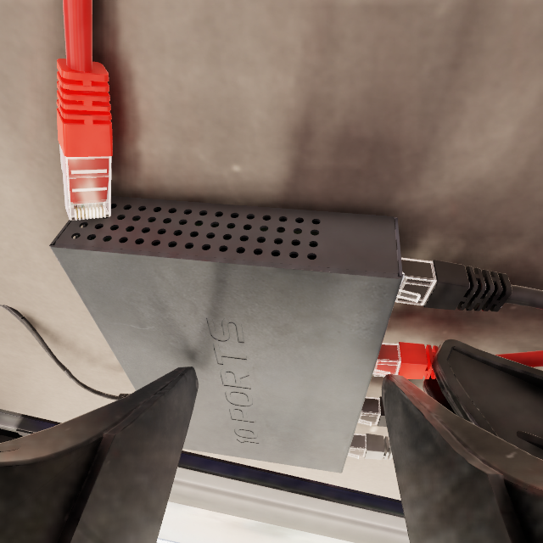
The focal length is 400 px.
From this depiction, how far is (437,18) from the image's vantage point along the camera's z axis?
8.3cm

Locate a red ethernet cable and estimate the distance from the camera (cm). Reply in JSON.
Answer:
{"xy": [74, 19], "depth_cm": 8.6}

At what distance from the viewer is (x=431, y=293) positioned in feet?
0.380

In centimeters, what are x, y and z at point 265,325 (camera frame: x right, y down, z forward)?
(-0.2, 1.7, 12.8)

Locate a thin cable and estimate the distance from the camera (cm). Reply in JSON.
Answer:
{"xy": [39, 338], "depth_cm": 20.4}

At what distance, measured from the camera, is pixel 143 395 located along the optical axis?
111mm

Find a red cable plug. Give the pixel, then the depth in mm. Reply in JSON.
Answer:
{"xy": [78, 131], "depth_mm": 101}

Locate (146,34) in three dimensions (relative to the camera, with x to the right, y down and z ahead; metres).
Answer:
(-0.030, -0.056, 0.095)

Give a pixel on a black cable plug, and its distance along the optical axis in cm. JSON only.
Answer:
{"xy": [417, 289], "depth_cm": 11.6}

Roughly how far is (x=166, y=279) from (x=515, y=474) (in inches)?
3.69

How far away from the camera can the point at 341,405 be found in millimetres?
160

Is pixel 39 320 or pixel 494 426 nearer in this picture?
pixel 494 426

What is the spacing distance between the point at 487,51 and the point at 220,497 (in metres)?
0.424

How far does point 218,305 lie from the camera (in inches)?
4.87

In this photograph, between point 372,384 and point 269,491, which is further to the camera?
point 269,491

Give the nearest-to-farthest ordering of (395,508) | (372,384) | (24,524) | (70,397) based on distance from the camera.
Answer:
(24,524), (372,384), (70,397), (395,508)

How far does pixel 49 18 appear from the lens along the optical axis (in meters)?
0.095

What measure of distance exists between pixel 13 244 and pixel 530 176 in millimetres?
181

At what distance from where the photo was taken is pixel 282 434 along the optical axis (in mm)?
192

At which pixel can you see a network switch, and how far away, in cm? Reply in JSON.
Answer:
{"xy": [316, 316], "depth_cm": 12.0}

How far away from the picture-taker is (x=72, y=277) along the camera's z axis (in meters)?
0.125
